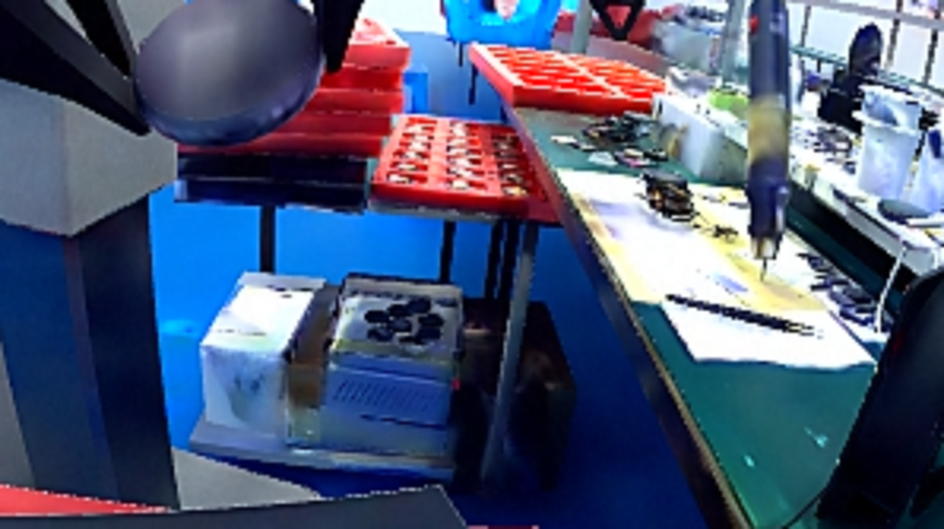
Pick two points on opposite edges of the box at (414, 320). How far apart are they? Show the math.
Actual span ~ 24.5 cm
Endpoints: (332, 313), (462, 325)
Span in the image = sqrt((462 - 332)**2 + (325 - 313)**2) = 131 px
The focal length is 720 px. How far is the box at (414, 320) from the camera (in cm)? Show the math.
Distance = focal length * actual span / span in the image = 720 * 24.5 / 131 = 134.7 cm
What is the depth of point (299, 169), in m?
1.042
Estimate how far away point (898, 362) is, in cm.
24.7
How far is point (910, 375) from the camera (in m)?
0.242
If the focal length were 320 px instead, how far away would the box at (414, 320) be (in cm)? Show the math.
Distance = focal length * actual span / span in the image = 320 * 24.5 / 131 = 59.8 cm
